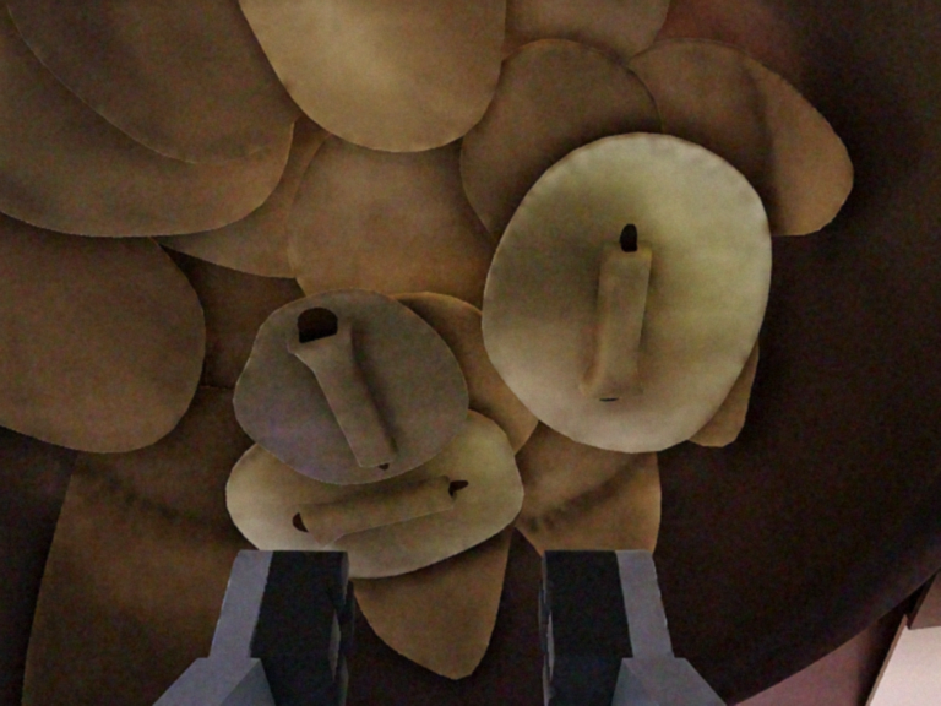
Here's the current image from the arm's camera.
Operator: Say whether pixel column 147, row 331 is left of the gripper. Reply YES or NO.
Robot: YES.
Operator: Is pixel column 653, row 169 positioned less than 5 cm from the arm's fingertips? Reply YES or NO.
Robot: NO.
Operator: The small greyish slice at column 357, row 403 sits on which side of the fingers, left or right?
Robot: Left.
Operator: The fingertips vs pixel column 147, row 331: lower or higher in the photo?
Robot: Lower.
